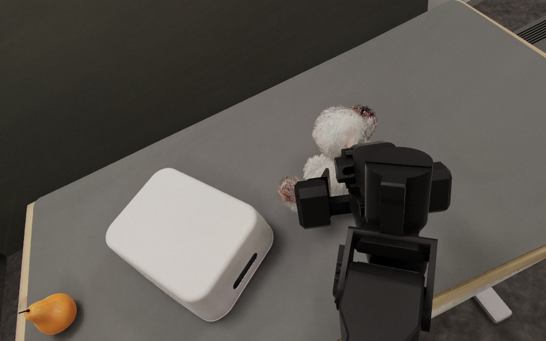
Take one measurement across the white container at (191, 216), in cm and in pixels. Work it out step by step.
Actual size ~ 19.6 cm
Edge pixels: (156, 285), (226, 193)
Size in the image = sqrt((226 - 156)**2 + (285 - 193)**2) = 116 px
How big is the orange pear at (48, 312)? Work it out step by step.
Actual size ~ 7.0 cm
Edge pixels: (42, 299), (59, 332)
Size in the image = sqrt((59 - 42)**2 + (332 - 299)**2) = 37 px
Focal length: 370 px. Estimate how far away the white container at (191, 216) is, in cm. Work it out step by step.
Distance = focal length * actual size / size in the image = 370 * 19.6 / 116 = 62.5 cm
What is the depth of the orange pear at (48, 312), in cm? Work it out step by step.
Distance = focal length * actual size / size in the image = 370 * 7.0 / 37 = 70.0 cm
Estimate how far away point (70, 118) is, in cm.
153.1
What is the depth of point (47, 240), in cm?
86.7
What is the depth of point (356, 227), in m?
0.336
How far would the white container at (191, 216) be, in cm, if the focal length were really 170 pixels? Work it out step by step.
Distance = focal length * actual size / size in the image = 170 * 19.6 / 116 = 28.7 cm
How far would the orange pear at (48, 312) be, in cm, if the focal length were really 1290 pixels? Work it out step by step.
Distance = focal length * actual size / size in the image = 1290 * 7.0 / 37 = 244.1 cm
